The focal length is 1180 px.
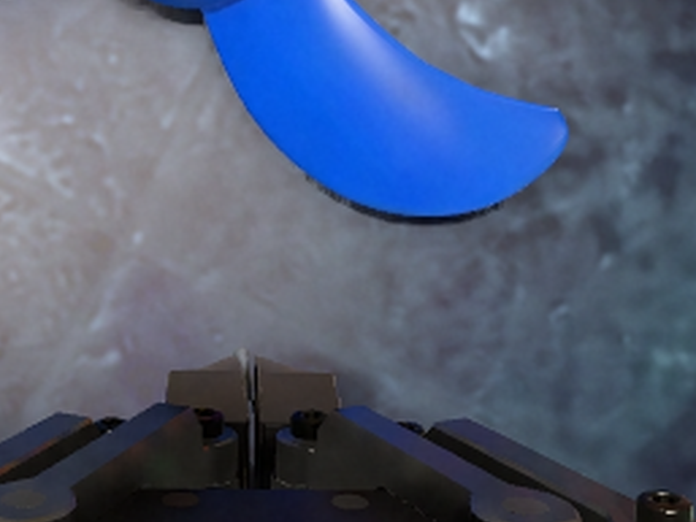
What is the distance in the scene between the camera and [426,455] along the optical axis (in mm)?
138

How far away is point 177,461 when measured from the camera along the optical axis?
14.8cm

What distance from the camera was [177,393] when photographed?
0.600ft

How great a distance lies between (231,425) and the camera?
17.1 centimetres

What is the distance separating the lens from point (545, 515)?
0.123m

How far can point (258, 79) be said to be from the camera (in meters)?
0.287

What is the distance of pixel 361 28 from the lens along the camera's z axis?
28.1 centimetres

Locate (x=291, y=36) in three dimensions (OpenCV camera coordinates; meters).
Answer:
(-0.014, -0.053, 0.282)

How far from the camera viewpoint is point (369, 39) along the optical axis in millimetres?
281

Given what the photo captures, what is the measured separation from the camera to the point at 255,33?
0.930 feet

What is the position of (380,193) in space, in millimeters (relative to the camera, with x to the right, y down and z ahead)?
(7, -16, 289)
